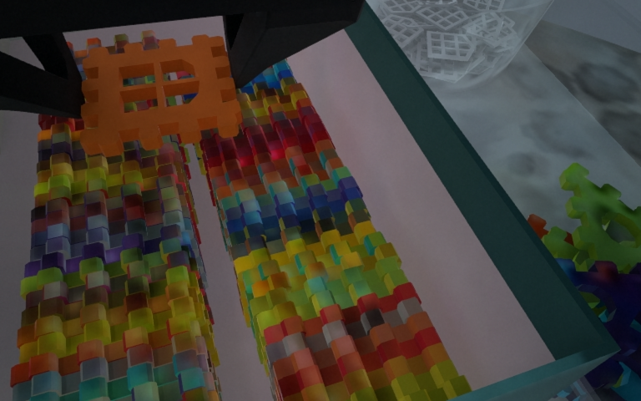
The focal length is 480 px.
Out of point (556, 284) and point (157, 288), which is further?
point (157, 288)

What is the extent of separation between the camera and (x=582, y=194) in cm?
20.1

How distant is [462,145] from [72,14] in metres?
0.087

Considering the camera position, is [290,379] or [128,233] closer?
[290,379]

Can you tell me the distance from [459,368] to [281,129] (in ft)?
0.337

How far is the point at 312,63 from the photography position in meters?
0.223

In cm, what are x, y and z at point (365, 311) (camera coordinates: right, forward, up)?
(1.3, 13.9, -3.2)

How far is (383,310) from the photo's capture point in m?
0.144

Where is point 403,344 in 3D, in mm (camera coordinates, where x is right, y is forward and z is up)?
(24, 138, -41)

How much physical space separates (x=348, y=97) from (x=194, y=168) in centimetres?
8.8

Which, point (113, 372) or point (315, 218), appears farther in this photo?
point (315, 218)

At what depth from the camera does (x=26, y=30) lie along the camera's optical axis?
0.247 ft

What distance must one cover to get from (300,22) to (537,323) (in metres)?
0.081

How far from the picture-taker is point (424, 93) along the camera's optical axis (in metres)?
0.130

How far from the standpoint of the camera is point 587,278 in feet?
0.557

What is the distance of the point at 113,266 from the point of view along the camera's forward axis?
0.489 ft

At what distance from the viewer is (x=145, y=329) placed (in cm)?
13.3

